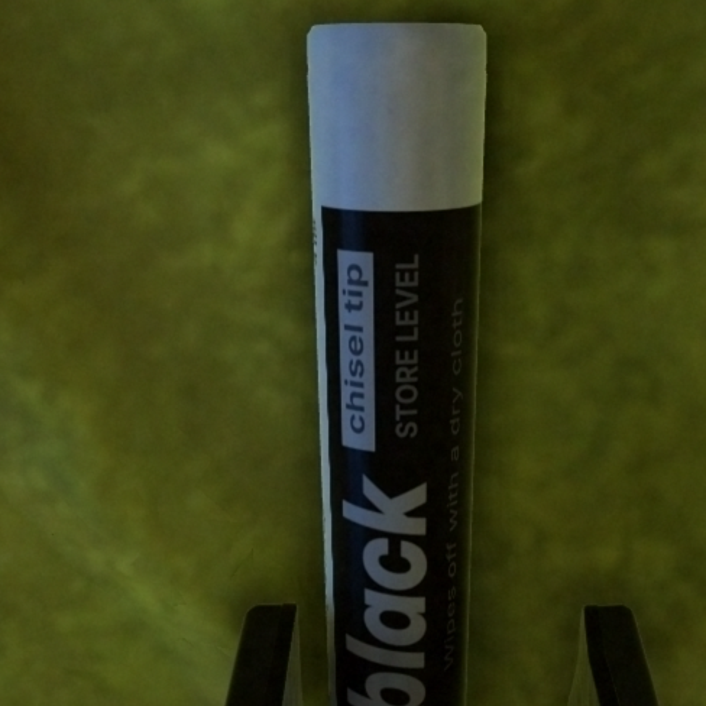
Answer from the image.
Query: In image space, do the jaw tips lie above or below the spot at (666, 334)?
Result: Below
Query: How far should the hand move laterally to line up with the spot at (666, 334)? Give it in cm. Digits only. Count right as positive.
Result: +3
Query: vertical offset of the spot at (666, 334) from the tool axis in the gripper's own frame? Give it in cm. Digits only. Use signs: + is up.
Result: +4
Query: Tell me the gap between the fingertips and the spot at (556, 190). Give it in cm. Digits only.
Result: 6
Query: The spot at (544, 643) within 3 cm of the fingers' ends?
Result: Yes
